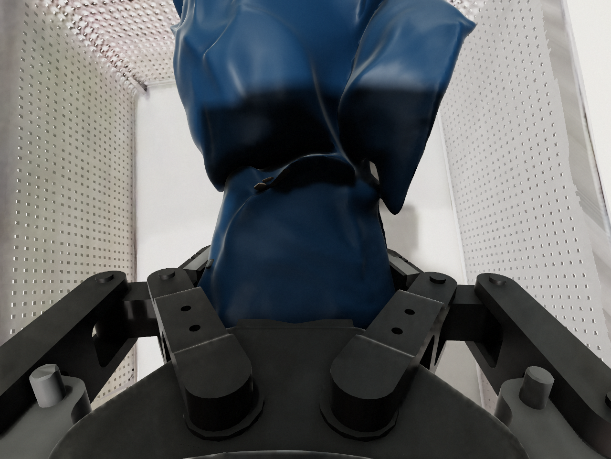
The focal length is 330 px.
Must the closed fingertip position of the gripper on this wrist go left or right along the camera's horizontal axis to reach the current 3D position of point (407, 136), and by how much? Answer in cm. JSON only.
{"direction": "right", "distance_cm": 3.6}

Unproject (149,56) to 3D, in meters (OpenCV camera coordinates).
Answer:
(-0.120, -0.133, 0.257)

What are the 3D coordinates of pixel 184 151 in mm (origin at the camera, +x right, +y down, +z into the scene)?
(-100, -65, 276)

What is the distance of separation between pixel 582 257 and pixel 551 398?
0.400 feet

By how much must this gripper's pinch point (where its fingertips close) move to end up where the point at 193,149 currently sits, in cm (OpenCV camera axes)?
(-9.0, -7.7, 12.1)

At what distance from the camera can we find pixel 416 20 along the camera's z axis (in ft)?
0.346

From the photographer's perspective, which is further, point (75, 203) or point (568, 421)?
point (75, 203)

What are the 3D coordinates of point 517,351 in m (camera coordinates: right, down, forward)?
(0.054, 0.031, 0.085)

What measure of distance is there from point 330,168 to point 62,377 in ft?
0.305

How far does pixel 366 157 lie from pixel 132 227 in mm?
217

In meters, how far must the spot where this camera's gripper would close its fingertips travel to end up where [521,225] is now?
0.141

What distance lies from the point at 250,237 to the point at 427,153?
8.75 inches

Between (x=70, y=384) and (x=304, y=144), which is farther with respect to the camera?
(x=304, y=144)

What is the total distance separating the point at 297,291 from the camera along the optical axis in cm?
10.0

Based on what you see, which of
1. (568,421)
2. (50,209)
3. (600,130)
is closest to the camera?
(568,421)

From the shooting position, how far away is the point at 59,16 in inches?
7.97

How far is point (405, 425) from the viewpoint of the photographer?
0.197ft

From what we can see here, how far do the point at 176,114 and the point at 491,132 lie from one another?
0.242 meters

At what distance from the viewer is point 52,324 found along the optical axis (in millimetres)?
85

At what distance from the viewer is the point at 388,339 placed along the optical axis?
0.073 meters

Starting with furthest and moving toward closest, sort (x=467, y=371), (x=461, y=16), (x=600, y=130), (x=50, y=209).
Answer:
(x=600, y=130) > (x=467, y=371) > (x=50, y=209) > (x=461, y=16)

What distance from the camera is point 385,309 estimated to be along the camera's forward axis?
0.274 ft

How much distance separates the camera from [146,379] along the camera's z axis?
0.070 meters

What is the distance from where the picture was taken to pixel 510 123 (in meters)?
0.206

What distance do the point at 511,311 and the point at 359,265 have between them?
0.044 meters

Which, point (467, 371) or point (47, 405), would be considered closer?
point (47, 405)

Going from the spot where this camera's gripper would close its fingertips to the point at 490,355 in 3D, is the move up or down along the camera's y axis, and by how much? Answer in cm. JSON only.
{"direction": "down", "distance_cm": 2.8}
